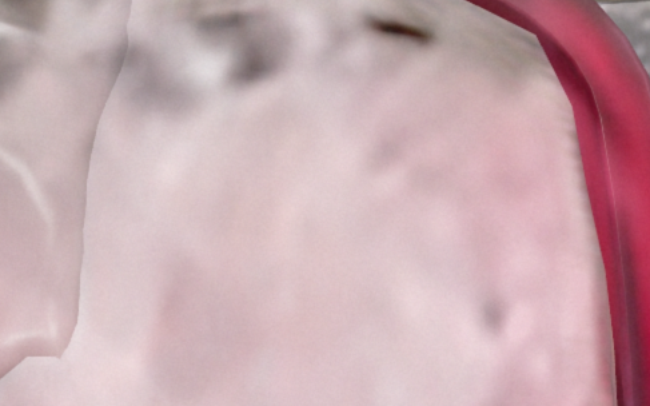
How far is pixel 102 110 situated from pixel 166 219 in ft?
0.065

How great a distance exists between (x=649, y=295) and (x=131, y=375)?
8.8 centimetres

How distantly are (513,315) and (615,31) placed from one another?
0.068m

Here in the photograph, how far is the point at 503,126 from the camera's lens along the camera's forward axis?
0.449 ft

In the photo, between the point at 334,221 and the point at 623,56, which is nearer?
the point at 334,221

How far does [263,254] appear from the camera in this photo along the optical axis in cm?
13.3

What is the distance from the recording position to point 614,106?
0.166 metres

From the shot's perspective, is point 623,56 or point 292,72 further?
point 623,56

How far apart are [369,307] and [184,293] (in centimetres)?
2.7

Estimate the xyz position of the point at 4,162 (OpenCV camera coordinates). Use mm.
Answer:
(-47, -6, 133)

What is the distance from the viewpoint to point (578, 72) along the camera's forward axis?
0.169 m

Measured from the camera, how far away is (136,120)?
0.450ft

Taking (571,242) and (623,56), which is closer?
(571,242)

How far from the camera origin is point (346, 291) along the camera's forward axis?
5.17 inches

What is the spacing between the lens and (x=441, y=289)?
13.0 cm

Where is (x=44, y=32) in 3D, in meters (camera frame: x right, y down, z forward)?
(-0.041, -0.025, 0.133)

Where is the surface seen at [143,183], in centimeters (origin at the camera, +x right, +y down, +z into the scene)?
(-2.7, -0.3, 13.6)

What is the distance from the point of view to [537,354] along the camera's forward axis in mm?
128

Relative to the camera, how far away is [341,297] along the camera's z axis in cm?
13.1

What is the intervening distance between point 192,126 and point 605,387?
71mm
